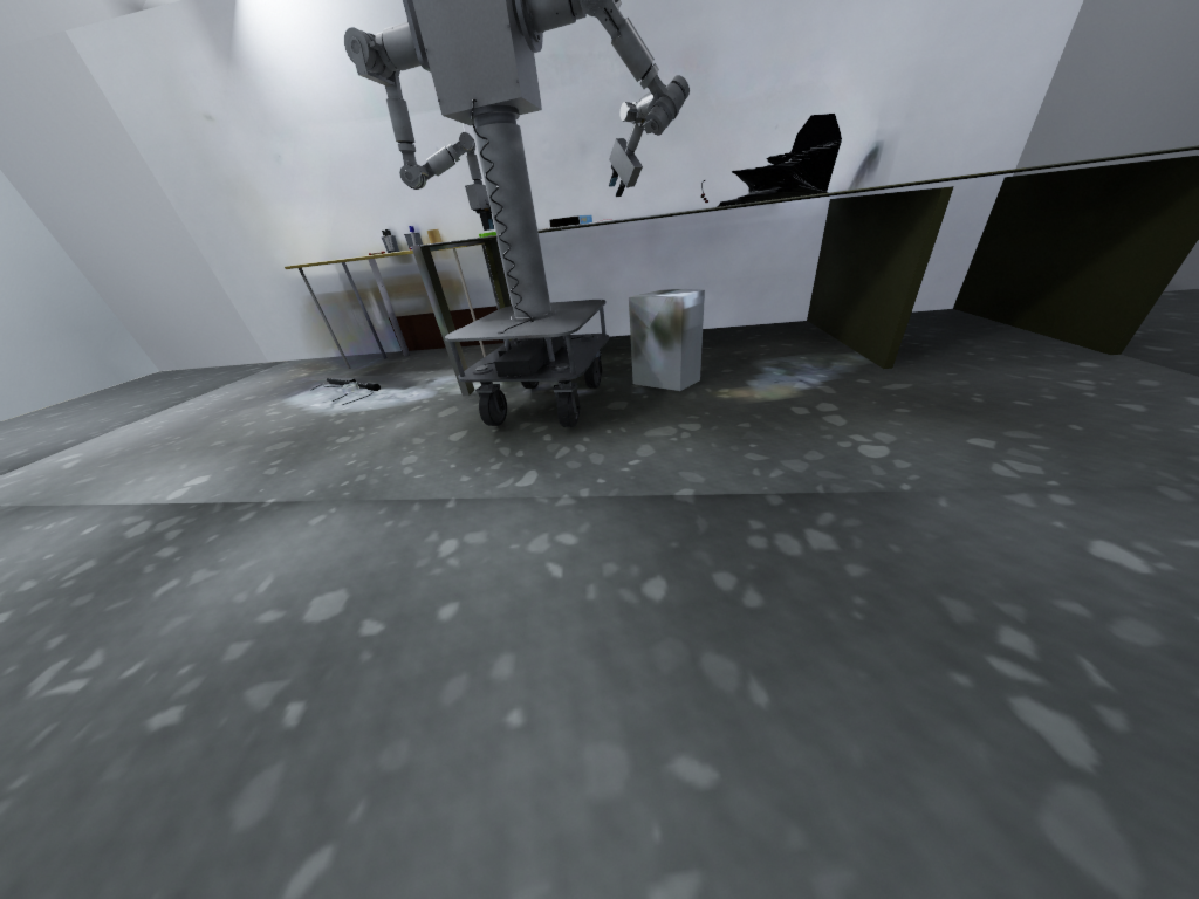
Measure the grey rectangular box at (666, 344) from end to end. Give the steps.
True span ~ 45.0 cm
Edge pixels: (666, 290), (666, 389)
Span in pixels = 389 - 290 = 99 px
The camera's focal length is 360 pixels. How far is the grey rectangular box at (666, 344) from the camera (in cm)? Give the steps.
Distance from the camera = focal length * true span / span in pixels = 360 * 45.0 / 99 = 163.6 cm
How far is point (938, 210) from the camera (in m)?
1.365
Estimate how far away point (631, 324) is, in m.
1.703
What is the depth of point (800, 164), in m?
1.501
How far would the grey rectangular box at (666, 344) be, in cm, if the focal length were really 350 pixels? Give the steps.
Distance from the camera = focal length * true span / span in pixels = 350 * 45.0 / 99 = 159.1 cm
